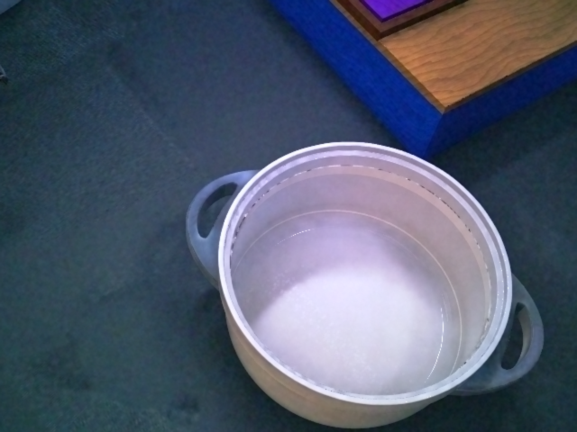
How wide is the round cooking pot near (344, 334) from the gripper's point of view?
~118mm
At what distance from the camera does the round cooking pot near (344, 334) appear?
~306mm
